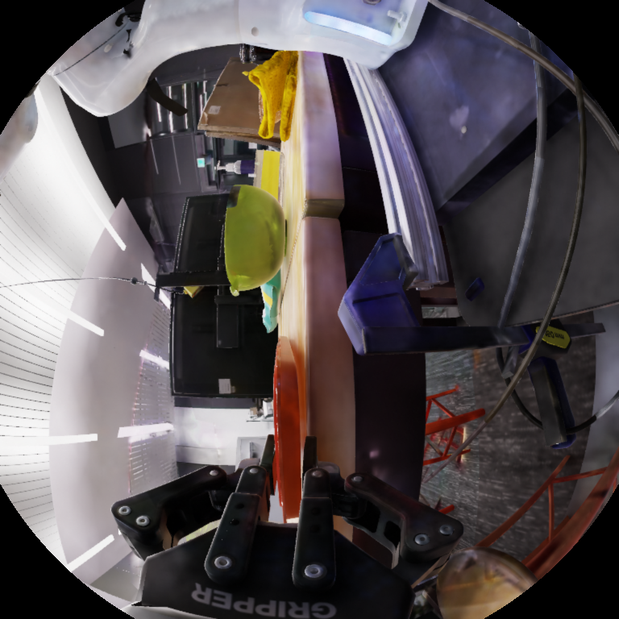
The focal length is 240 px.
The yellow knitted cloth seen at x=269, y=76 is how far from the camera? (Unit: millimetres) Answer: approximately 262 millimeters
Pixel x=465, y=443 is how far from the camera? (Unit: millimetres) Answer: approximately 77 millimeters
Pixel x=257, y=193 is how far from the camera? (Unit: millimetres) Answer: approximately 340 millimeters
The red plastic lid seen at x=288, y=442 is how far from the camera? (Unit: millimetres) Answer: approximately 109 millimeters
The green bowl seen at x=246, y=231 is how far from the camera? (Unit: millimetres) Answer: approximately 318 millimeters
